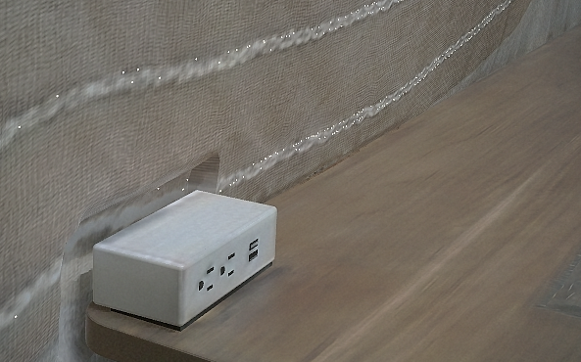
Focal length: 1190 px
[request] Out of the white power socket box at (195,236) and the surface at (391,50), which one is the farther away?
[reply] surface at (391,50)
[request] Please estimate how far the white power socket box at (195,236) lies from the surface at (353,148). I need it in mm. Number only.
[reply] 375
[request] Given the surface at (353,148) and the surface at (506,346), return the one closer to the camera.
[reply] surface at (506,346)
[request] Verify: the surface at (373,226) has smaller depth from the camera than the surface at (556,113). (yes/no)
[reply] yes
